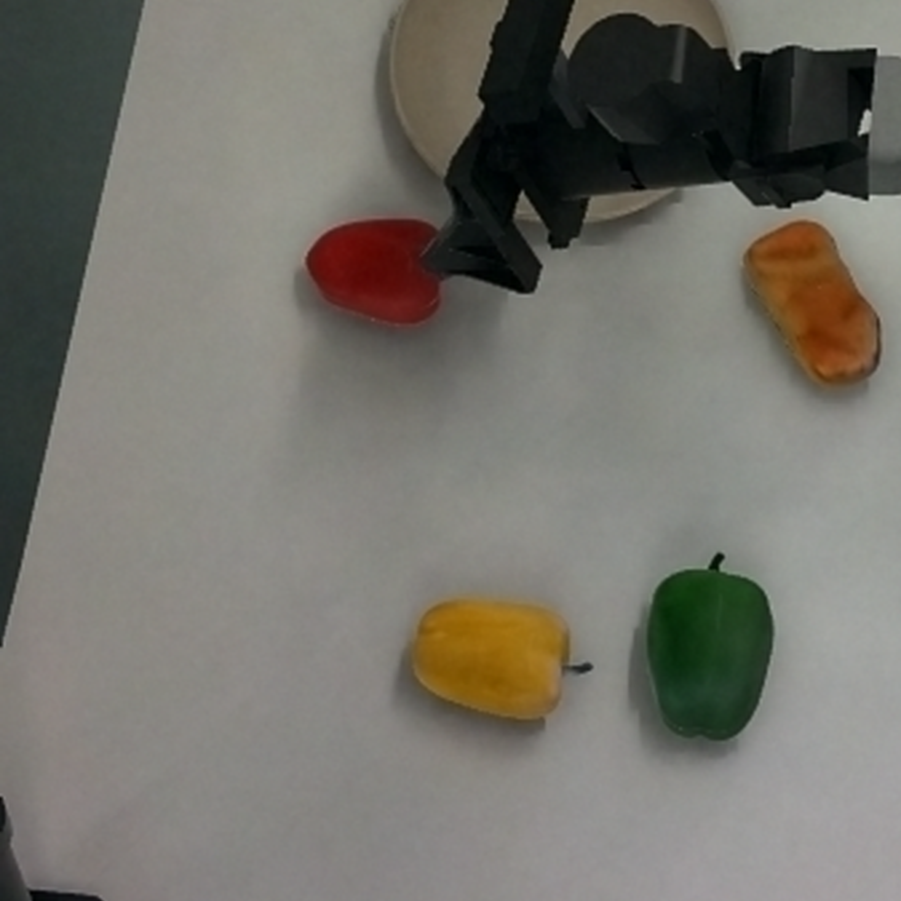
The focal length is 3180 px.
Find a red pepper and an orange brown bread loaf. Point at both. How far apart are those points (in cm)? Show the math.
Red pepper: pixel (354, 271), depth ≈ 193.1 cm
Orange brown bread loaf: pixel (806, 252), depth ≈ 199.2 cm
Difference across the image ≈ 27.4 cm
Depth difference = 199.2 − 193.1 = 6.1 cm
Straight-line distance = √(difference across the image² + depth difference²) = √(27.4² + 6.1²) = 28.1 cm
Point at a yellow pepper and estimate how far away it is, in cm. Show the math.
Position in the image: (514, 645)
Opposite edges: (414, 643), (585, 671)
Size in pixels = √((585 − 414)² + (671 − 643)²) = 173 px
True size ≈ 10.1 cm
Distance = focal length × true size ÷ size in pixels = 3180 × 10.1 ÷ 173 = 185.7 cm
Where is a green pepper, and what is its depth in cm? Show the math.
Position in the image: (701, 621)
Opposite edges: (709, 564), (709, 740)
Size in pixels = 740 − 564 = 176 px
True size ≈ 10.3 cm
Distance = focal length × true size ÷ size in pixels = 3180 × 10.3 ÷ 176 = 186.1 cm
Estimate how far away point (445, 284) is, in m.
1.99
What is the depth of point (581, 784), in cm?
187.1
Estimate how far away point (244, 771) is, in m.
1.84
